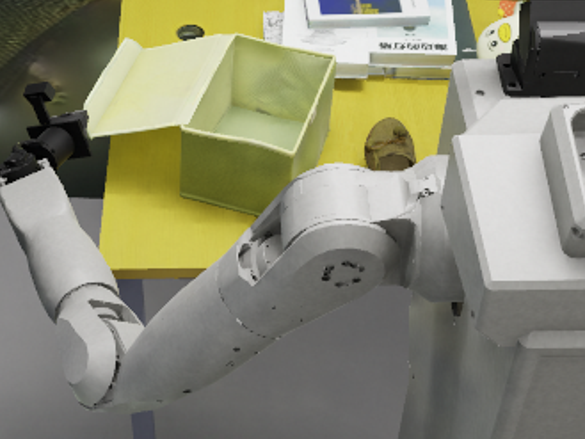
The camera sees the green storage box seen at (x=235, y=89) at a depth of 2.15 m.
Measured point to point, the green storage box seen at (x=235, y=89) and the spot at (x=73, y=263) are 0.69 m apart.
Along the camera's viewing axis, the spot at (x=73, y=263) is 1.56 m out.
